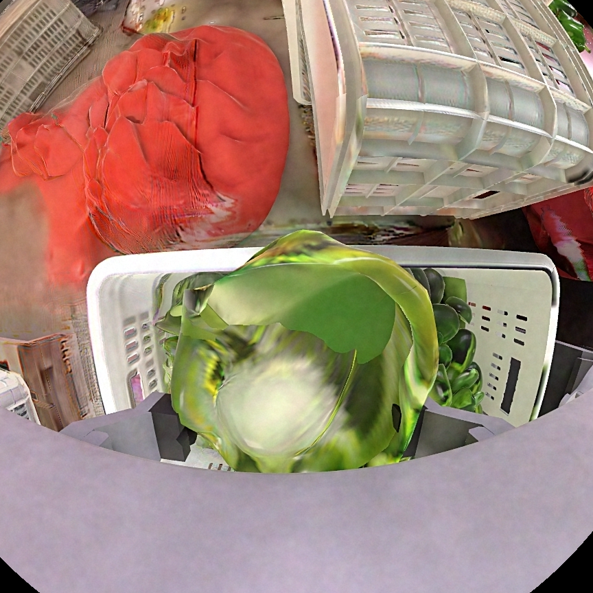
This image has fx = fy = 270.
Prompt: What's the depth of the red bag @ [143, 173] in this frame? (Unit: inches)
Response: 14.4 inches or so.

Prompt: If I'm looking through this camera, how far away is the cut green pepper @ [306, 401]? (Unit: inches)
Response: 3.0 inches, roughly.

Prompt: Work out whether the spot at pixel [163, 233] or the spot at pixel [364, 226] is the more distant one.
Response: The farther one is the spot at pixel [364, 226].

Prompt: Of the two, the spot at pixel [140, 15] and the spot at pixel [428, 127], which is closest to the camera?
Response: The spot at pixel [428, 127] is nearer.

